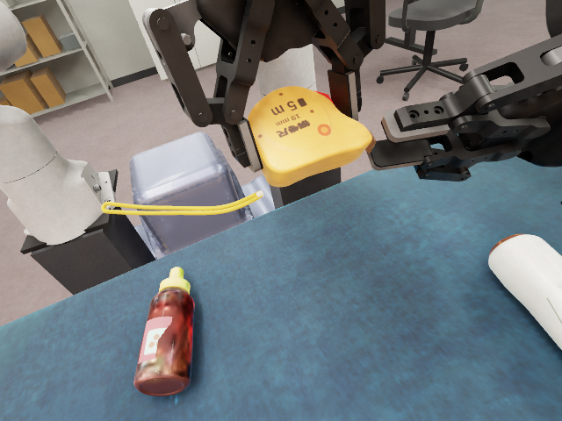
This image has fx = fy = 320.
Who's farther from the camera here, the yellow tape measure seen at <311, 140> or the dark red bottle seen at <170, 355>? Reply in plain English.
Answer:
The dark red bottle is the more distant one.
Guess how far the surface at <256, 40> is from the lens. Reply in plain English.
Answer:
I'd say 166 millimetres.
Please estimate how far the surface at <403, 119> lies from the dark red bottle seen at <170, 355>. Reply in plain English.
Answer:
Best guess: 323 millimetres.
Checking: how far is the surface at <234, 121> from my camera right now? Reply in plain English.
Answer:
It's 188 millimetres away.
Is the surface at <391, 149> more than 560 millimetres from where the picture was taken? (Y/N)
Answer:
N
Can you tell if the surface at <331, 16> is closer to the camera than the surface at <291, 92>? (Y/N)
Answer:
Y
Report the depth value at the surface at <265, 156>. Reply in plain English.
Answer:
Roughly 206 millimetres from the viewpoint.
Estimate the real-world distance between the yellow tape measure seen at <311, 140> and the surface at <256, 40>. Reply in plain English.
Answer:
Approximately 69 millimetres.
